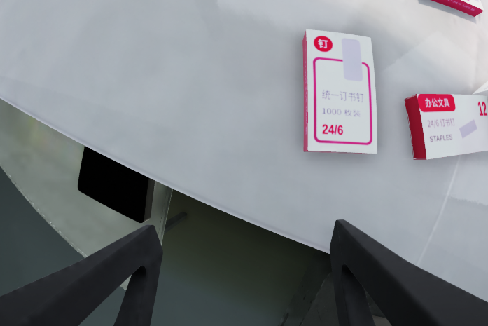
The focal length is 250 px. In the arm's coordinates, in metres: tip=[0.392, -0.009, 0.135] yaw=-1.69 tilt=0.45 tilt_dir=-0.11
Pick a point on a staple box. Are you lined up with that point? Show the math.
Staple box: at (335, 76)
Spot straight below the gripper: (251, 208)
Gap right in the image ≈ 0.044 m
Gap up in the image ≈ 0.072 m
Image right, in the arm's axes = (cos(yaw), sin(yaw)) = (cos(-1.69), sin(-1.69)) = (-0.119, -0.993)
Image up, in the arm's axes = (-sin(yaw), cos(yaw)) = (0.993, -0.119)
Move = gap right · image right + gap up · image up = 0.044 · (-0.119, -0.993) + 0.072 · (0.993, -0.119) = (0.066, -0.052) m
New position = tip + move = (0.392, -0.009) + (0.066, -0.052) = (0.458, -0.061) m
Distance to move = √(0.066² + (-0.052)²) = 0.084 m
Lined up (within 0.02 m)? 0.084 ≥ 0.02, so no
